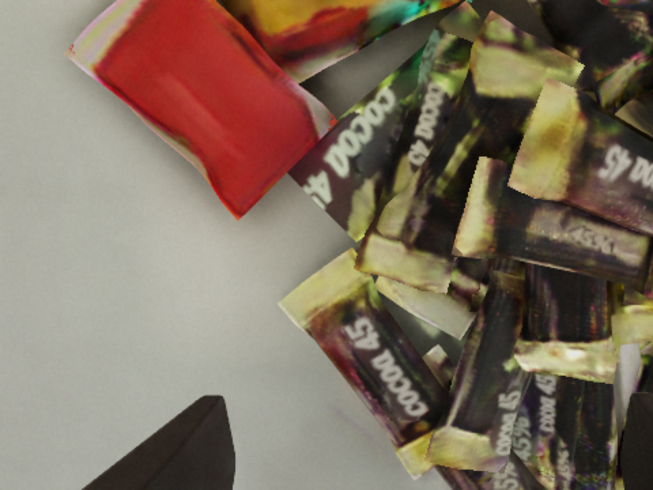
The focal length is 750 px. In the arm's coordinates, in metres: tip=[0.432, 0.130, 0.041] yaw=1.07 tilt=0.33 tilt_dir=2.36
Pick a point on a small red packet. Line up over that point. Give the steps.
Small red packet: at (187, 106)
Going straight down, the gripper lands at: (396, 268)
Gap right in the image: about -0.052 m
Gap up in the image: about 0.042 m
Image right, in the arm's axes = (cos(yaw), sin(yaw)) = (cos(1.07), sin(1.07)) = (0.480, 0.877)
Image up, in the arm's axes = (-sin(yaw), cos(yaw)) = (-0.877, 0.480)
Move = gap right * image right + gap up * image up = -0.052 * (0.480, 0.877) + 0.042 * (-0.877, 0.480) = (-0.062, -0.025) m
Target = tip + move = (0.432, 0.130) + (-0.062, -0.025) = (0.370, 0.105) m
Distance to move = sqrt((-0.062)^2 + (-0.025)^2) = 0.067 m
Lined up before the move (within 0.02 m)? 0.067 >= 0.02, so no
